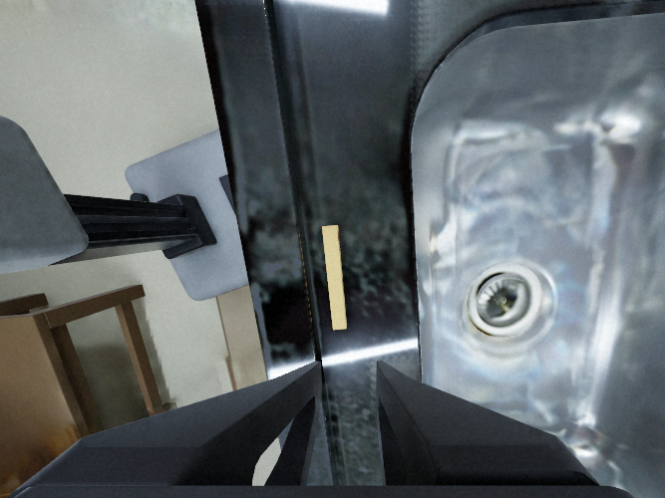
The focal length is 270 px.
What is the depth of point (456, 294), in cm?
38.8
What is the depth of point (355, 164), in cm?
19.5
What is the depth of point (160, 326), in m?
1.146
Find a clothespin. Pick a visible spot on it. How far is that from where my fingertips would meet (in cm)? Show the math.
Where the fingertips would meet: at (349, 376), depth ≈ 11.0 cm
Clothespin: at (331, 237), depth ≈ 19.1 cm
Forward = object depth − fingertip depth = 19.1 − 11.0 = 8.1 cm
Right of the fingertips ≈ -1.7 cm
Down from the fingertips ≈ -7.1 cm
Total distance = √(forward² + right² + down²) = √(8.1² + (-1.7)² + (-7.1)²) = 10.9 cm
